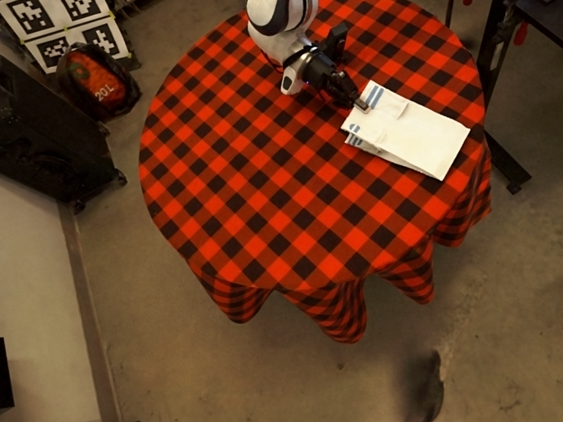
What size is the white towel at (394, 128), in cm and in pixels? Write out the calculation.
Real size ~ 24.9 cm
Opposite edges: (352, 108), (454, 157)
Apparent size = sqrt((454 - 352)**2 + (157 - 108)**2) = 113 px
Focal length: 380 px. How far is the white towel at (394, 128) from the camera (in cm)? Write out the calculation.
Depth = focal length * real size / apparent size = 380 * 24.9 / 113 = 83.7 cm
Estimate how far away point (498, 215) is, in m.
1.499
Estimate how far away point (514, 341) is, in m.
1.323
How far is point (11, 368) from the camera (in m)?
1.239
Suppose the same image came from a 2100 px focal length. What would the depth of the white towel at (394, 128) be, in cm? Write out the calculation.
Depth = focal length * real size / apparent size = 2100 * 24.9 / 113 = 462.7 cm
